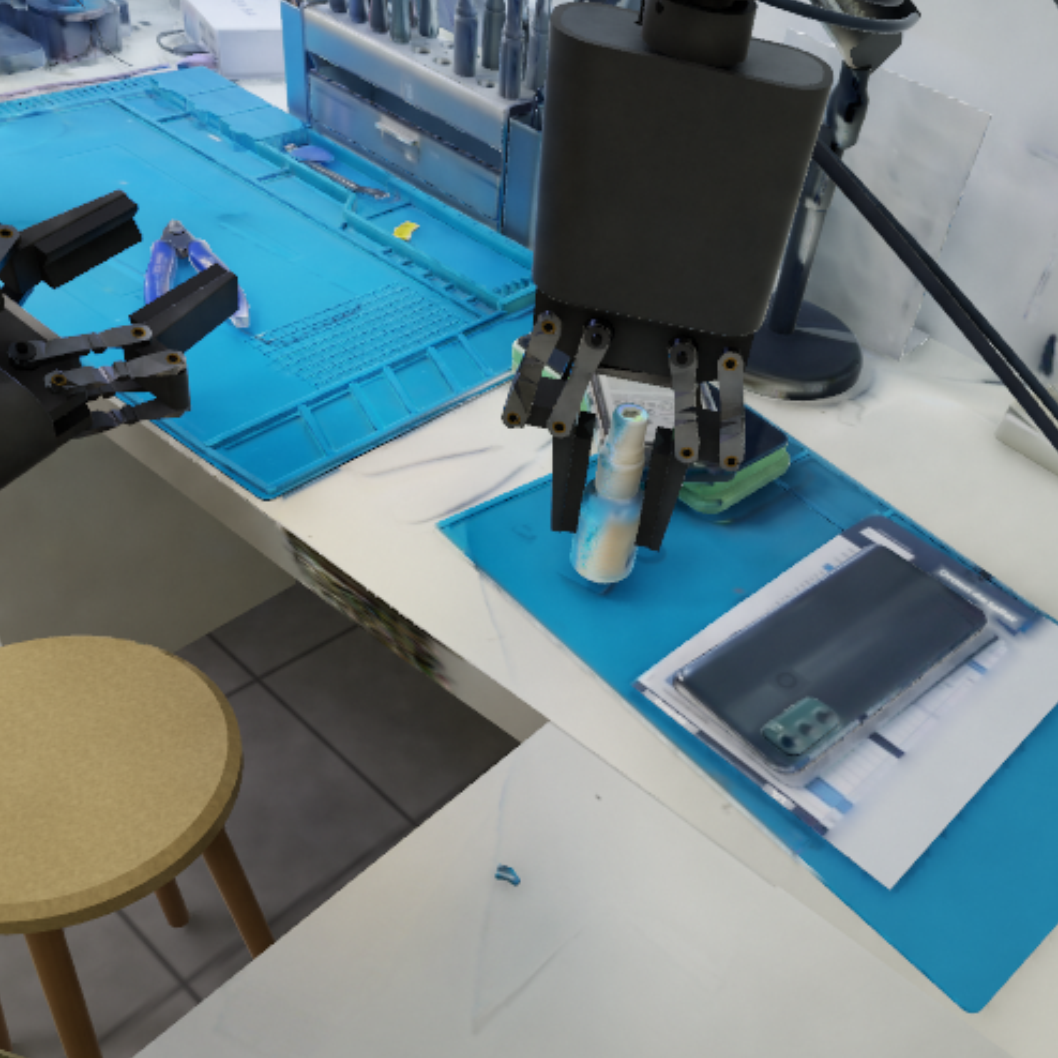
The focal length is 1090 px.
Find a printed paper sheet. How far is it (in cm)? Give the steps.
Location: (939, 735)
Endpoints: (762, 587), (993, 771)
Size in the image = sqrt((993 - 762)**2 + (771 - 587)**2) = 295 px
True size ~ 14.7 cm
Distance = focal length * true size / size in the image = 1090 * 14.7 / 295 = 54.3 cm
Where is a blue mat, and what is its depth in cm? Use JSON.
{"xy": [973, 885], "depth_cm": 46.0}
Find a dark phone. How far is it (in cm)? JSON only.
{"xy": [808, 699], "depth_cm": 50.1}
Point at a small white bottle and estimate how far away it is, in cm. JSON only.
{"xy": [594, 560], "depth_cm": 51.8}
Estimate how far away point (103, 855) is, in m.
0.726
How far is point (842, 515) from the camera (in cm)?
62.2
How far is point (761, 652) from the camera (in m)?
0.519
